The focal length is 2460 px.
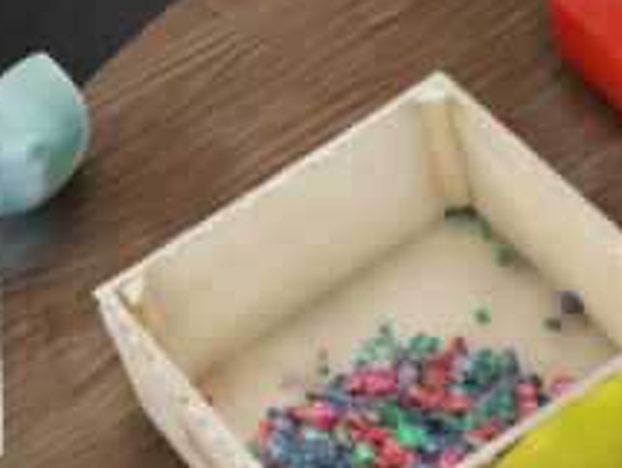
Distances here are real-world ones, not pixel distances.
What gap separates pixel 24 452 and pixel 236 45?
0.606ft

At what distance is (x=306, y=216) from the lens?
779mm

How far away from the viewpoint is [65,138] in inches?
32.88

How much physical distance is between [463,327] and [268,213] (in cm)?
7.3

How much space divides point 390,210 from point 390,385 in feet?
0.204

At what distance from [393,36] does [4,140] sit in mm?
151

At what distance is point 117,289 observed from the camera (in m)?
0.750

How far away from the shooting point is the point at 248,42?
897 millimetres

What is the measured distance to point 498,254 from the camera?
2.607 feet

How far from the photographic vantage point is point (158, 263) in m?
0.753

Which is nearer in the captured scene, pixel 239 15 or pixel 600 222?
pixel 600 222

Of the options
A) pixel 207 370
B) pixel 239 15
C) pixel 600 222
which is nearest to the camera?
pixel 600 222

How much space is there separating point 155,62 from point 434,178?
0.144 metres

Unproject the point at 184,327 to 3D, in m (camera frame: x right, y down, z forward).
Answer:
(-0.040, 0.029, 0.777)

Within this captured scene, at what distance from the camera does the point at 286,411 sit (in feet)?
2.538

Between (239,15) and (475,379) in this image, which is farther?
(239,15)

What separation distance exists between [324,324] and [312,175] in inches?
2.16

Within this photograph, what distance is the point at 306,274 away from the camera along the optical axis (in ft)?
2.610

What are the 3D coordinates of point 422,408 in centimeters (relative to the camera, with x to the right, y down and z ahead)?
(3.4, 5.4, 76.6)

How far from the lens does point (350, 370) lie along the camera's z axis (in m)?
0.783

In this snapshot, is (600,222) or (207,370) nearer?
(600,222)

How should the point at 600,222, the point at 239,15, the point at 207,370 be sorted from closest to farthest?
the point at 600,222 → the point at 207,370 → the point at 239,15

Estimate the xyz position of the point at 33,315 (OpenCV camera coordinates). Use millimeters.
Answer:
(-94, 28, 833)
